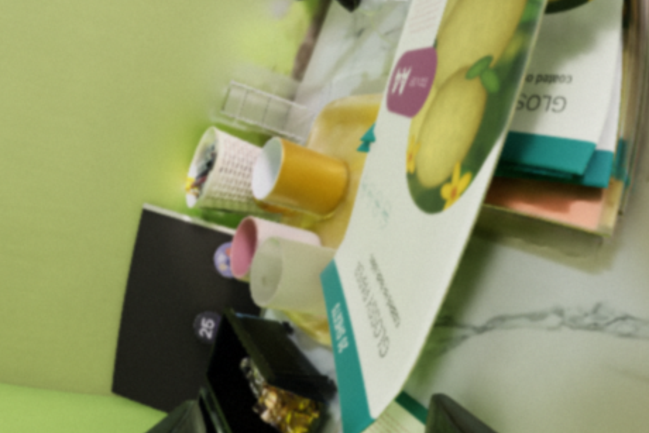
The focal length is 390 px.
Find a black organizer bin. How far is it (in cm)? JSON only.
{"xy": [264, 340], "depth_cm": 51.1}
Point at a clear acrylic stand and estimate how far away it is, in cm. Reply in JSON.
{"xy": [287, 120], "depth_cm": 60.4}
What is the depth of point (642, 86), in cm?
19.6
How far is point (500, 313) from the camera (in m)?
0.303
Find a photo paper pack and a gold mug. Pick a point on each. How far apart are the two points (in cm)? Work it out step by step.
Photo paper pack: pixel (415, 254), depth ≈ 21.5 cm
Gold mug: pixel (288, 178), depth ≈ 46.1 cm
Gap across the image ≈ 13.2 cm
Depth gap = 46.1 - 21.5 = 24.6 cm
Distance = sqrt(gap across the image^2 + depth gap^2) = sqrt(13.2^2 + 24.6^2) = 27.9 cm
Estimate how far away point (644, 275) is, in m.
0.207
